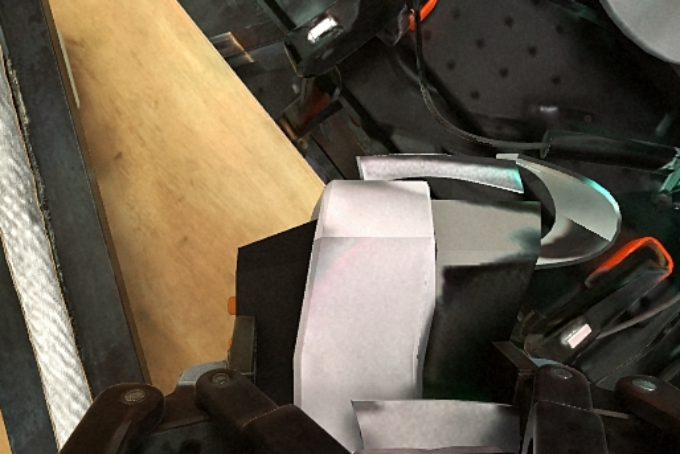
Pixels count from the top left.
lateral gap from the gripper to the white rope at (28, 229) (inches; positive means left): 6
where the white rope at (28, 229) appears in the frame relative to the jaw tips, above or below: above
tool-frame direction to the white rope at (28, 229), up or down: up
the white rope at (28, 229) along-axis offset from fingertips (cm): 8
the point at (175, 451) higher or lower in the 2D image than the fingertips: lower
